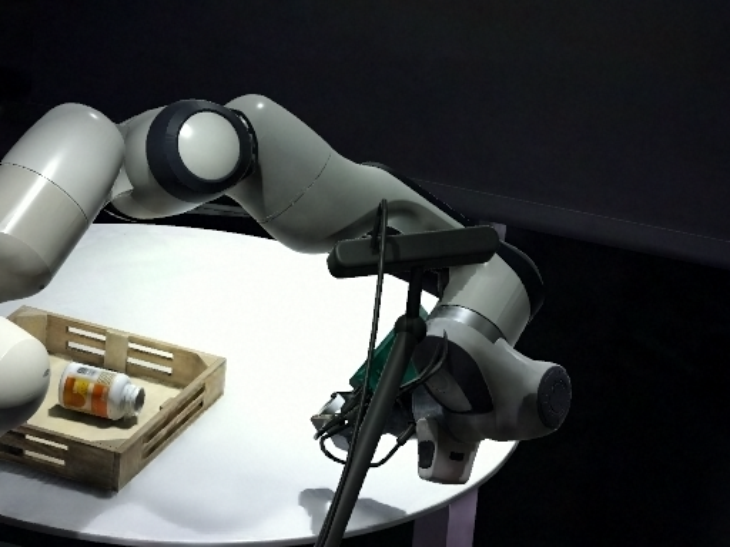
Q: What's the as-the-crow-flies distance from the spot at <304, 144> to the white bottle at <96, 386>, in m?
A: 0.6 metres
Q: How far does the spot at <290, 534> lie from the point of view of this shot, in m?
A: 3.3 metres
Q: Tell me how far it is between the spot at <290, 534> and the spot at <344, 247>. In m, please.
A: 0.5 metres
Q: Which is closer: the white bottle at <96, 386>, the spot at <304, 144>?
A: the spot at <304, 144>
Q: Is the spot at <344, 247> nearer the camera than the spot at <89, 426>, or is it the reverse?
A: the spot at <344, 247>
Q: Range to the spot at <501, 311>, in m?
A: 3.2 metres
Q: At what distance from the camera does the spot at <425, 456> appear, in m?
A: 3.3 metres
